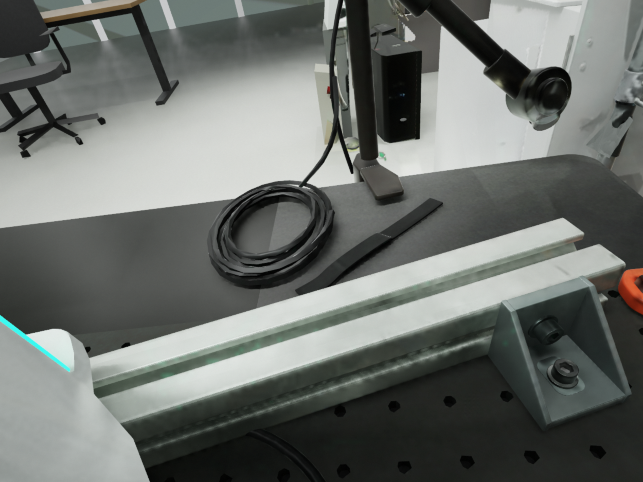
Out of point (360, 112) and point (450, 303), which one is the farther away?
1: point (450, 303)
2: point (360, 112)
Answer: 2: point (360, 112)
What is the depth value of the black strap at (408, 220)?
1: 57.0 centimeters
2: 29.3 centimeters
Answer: 2: 29.3 centimeters
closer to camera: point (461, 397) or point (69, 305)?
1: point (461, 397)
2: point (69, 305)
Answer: 1: point (461, 397)
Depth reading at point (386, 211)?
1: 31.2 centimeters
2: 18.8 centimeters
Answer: 1: 31.2 centimeters
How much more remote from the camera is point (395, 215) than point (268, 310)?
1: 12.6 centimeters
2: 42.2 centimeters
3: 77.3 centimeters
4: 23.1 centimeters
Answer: 1: 12.6 centimeters
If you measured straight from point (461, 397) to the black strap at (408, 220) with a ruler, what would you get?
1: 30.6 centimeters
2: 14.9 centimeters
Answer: 2: 14.9 centimeters
